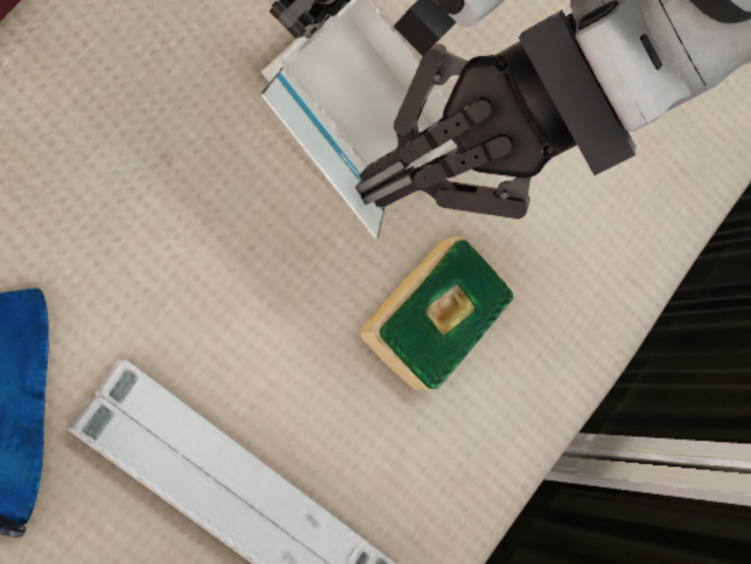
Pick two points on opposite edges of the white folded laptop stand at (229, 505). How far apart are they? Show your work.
Physical span ≈ 6.1 cm
Edge pixels: (210, 532), (262, 461)
Apparent span = sqrt((262 - 210)^2 + (532 - 461)^2) = 88 px
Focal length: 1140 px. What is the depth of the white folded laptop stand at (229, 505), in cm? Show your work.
Depth = focal length * physical span / apparent span = 1140 * 6.1 / 88 = 79.0 cm
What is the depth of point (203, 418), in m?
0.797
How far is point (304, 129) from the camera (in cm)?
76.6
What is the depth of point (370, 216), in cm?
77.2
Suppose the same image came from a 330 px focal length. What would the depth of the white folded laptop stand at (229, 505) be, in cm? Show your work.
Depth = focal length * physical span / apparent span = 330 * 6.1 / 88 = 22.9 cm
